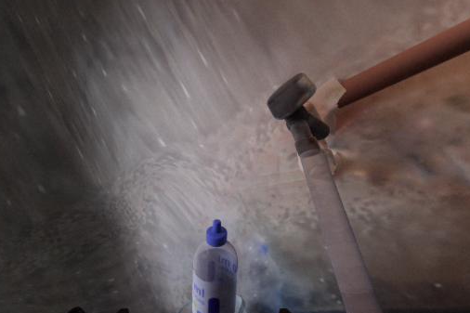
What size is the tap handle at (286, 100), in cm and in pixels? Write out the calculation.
Real span ≈ 3.8 cm
Edge pixels: (272, 115), (309, 78)
Apparent span = sqrt((309 - 272)^2 + (115 - 78)^2) = 52 px
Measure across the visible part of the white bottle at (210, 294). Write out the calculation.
Real span ≈ 5.7 cm
Edge pixels: (192, 294), (235, 295)
Apparent span = sqrt((235 - 192)^2 + (295 - 294)^2) = 43 px
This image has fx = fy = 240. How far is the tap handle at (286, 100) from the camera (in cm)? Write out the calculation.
Distance = focal length * real span / apparent span = 240 * 3.8 / 52 = 17.5 cm
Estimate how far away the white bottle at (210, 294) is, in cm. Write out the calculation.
Distance = focal length * real span / apparent span = 240 * 5.7 / 43 = 31.8 cm
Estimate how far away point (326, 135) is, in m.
0.202
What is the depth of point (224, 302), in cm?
30.0
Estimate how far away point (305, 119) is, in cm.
18.5
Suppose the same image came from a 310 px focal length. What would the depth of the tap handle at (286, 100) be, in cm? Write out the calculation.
Distance = focal length * real span / apparent span = 310 * 3.8 / 52 = 22.7 cm
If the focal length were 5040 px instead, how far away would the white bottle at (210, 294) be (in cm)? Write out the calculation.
Distance = focal length * real span / apparent span = 5040 * 5.7 / 43 = 668.1 cm
